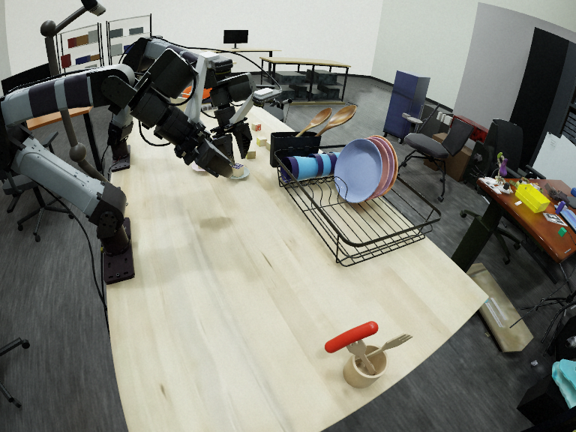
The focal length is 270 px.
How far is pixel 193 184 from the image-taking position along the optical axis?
30.04 inches

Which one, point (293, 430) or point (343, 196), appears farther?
point (343, 196)

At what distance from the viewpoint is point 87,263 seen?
1470 millimetres

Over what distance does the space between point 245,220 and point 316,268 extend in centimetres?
21.3

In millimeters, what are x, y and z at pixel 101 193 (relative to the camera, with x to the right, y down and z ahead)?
(-357, -44, 438)

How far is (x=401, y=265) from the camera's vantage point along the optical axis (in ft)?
1.906

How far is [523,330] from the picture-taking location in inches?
46.73

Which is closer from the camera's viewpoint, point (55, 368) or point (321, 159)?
point (321, 159)

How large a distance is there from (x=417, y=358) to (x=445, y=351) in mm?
1166

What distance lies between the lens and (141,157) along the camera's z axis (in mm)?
879

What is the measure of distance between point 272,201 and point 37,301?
1.710m

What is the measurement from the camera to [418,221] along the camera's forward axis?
7.029ft

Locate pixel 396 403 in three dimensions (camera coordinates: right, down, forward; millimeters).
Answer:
(514, 888, 1011)

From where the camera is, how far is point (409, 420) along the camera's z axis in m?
0.934

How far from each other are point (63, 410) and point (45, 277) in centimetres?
95.2

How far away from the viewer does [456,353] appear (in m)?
1.205

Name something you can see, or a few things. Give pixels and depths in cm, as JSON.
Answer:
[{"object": "blue plate", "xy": [364, 154], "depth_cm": 70.3}, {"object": "black wire rack", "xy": [283, 166], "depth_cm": 69.2}, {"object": "brown wooden spoon", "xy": [346, 111], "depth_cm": 77.2}, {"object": "utensil", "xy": [360, 350], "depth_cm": 34.4}]

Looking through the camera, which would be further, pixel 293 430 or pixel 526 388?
pixel 526 388
